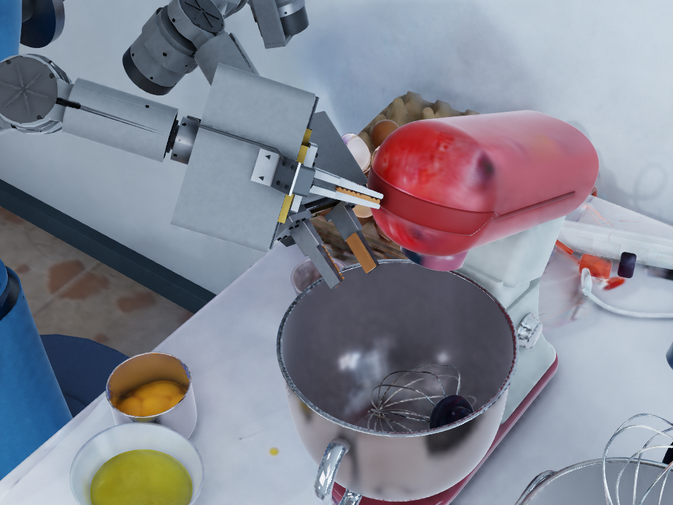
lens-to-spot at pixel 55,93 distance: 2.7 ft
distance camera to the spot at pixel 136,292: 7.9 ft
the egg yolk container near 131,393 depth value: 3.8 ft
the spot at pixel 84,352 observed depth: 6.4 ft
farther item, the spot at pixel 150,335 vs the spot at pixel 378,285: the spot at pixel 150,335
